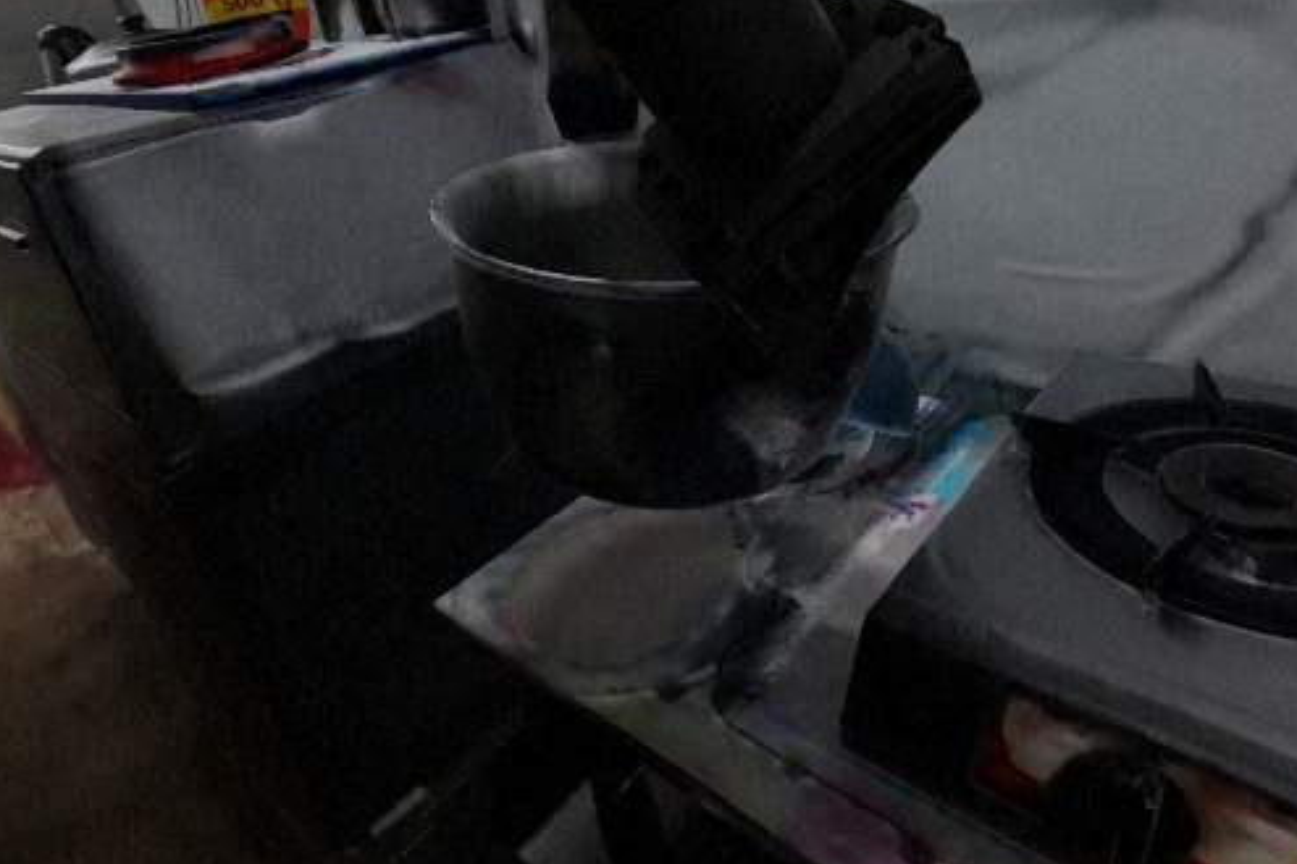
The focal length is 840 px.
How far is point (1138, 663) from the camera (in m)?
0.374
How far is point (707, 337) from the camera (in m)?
0.308
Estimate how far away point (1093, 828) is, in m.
0.356
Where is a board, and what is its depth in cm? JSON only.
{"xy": [290, 80], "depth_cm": 74.1}
